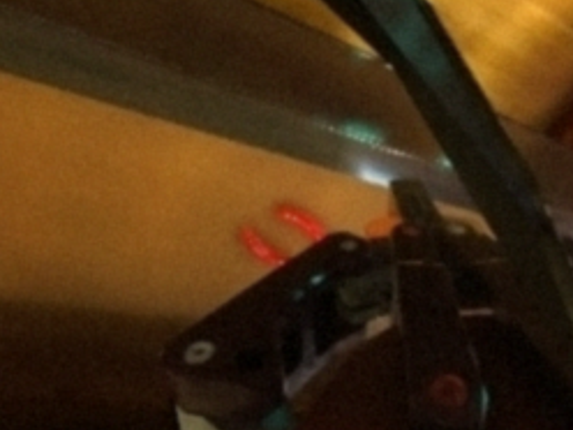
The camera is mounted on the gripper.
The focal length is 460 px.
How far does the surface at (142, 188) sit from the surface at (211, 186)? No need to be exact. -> 4 centimetres
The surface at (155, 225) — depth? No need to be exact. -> 34 centimetres
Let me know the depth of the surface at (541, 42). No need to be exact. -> 104 centimetres
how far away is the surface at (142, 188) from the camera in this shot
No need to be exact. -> 31 centimetres
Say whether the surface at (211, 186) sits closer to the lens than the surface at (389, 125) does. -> no
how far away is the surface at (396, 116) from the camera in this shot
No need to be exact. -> 22 centimetres
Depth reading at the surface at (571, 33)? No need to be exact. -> 103 centimetres
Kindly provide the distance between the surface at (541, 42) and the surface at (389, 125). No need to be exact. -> 110 centimetres
